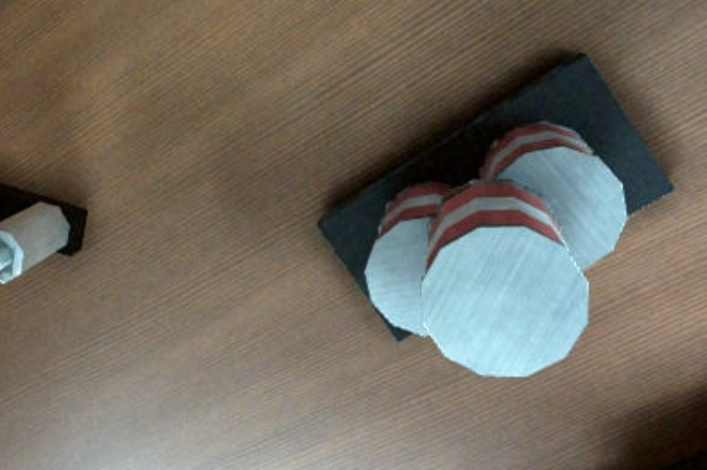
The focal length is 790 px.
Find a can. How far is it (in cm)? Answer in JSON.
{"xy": [481, 278], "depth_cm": 20.1}
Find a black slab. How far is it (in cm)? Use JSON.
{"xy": [569, 90], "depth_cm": 28.7}
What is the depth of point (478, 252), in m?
0.200
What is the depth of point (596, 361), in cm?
32.2
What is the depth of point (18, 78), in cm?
35.0
